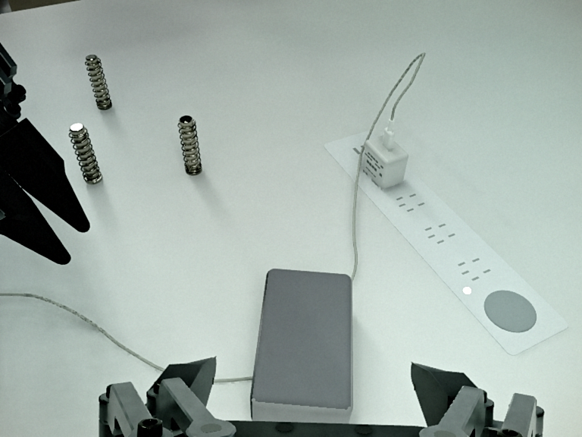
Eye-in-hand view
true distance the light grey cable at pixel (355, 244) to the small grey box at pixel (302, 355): 0.13 m
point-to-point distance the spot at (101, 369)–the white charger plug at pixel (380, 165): 0.28 m
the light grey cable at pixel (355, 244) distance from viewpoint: 0.43 m
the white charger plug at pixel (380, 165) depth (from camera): 0.47 m
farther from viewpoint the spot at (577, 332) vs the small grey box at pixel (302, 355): The spot at (577, 332)
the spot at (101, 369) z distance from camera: 0.35 m
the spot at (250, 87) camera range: 0.60 m
